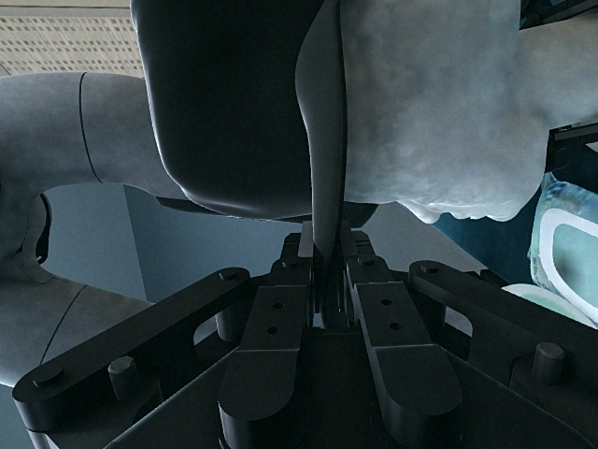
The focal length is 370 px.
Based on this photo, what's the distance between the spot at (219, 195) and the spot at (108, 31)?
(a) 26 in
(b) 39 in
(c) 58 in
b

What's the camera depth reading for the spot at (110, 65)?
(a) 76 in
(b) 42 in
b

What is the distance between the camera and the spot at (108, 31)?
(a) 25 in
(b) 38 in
b

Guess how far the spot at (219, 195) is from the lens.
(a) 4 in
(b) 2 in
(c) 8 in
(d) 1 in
c

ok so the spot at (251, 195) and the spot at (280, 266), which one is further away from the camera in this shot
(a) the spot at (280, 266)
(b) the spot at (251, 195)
b

